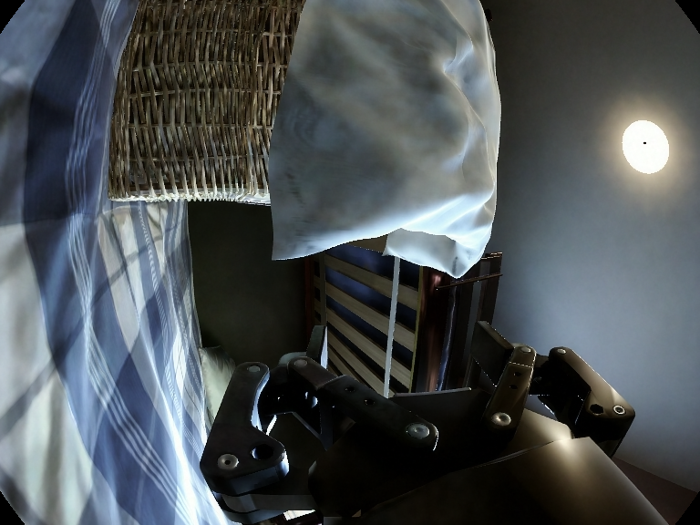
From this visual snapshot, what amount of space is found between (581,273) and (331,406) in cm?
174.2

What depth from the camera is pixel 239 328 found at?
1.69 metres

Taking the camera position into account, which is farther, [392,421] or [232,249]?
[232,249]

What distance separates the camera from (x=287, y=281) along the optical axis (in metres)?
1.80

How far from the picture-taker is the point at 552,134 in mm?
1285

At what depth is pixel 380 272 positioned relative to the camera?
45.64 inches

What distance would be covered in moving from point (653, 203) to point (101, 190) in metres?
1.86

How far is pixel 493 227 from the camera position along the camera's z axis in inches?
70.00

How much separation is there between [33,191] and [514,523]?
0.723 ft

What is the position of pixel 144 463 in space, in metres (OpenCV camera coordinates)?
(-0.197, 0.193, 0.178)

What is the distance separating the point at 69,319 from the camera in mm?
120

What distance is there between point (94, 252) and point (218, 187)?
0.17 m

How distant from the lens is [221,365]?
1.25m

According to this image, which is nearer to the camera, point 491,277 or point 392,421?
point 392,421

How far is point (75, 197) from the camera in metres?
0.14

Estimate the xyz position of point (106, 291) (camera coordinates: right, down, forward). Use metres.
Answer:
(-0.238, 0.028, 0.210)

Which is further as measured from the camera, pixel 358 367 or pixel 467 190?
pixel 358 367

